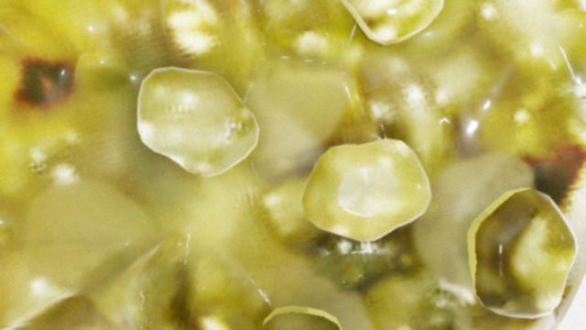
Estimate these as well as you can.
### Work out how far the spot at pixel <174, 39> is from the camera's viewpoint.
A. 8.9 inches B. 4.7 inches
B.

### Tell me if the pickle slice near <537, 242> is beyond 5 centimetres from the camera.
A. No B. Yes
B.

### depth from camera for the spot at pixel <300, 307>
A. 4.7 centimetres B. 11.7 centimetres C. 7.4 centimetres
B.

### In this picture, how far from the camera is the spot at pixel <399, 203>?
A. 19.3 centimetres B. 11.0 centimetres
B.

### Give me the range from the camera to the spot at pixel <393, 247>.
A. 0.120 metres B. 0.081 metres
A.

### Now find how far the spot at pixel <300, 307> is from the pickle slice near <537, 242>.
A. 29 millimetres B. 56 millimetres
B.

